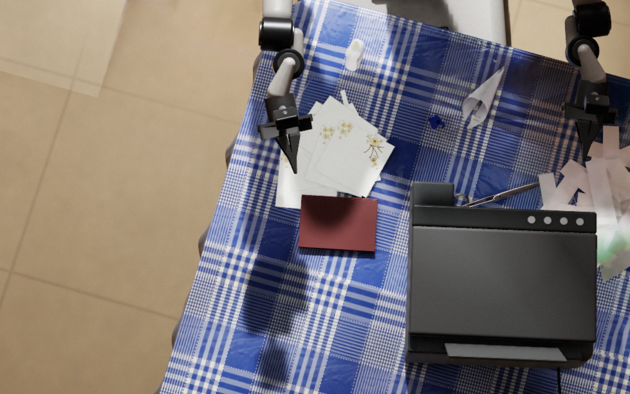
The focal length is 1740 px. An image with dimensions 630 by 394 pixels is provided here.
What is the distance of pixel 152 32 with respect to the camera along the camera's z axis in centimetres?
427.4

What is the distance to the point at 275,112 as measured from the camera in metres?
3.122

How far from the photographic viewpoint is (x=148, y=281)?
413.2cm

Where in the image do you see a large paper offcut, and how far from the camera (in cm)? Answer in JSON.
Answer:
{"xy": [602, 215], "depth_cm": 339.8}

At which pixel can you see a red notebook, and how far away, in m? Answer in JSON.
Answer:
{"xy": [322, 227], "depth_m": 3.397}

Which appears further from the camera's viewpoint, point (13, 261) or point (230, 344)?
point (13, 261)

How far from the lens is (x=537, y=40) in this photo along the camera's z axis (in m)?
4.265

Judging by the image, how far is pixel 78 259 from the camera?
414.5 centimetres

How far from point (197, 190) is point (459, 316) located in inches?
45.40

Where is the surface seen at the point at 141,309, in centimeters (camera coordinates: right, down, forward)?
(-41.3, 26.7, 411.7)

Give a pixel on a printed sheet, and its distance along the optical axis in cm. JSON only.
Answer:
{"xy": [328, 113], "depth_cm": 345.9}

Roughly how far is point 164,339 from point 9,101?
70.4 cm

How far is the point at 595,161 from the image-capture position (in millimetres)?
3427

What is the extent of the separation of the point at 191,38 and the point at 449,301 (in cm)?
133.5

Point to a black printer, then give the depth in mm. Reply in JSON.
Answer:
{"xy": [517, 261], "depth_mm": 3218}

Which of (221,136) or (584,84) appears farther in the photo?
(221,136)

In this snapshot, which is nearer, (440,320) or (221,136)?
(440,320)

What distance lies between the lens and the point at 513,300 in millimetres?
3202

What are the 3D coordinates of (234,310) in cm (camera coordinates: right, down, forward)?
(-15.6, 22.1, 337.4)

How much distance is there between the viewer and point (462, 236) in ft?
10.595

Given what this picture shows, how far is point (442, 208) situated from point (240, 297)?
439mm
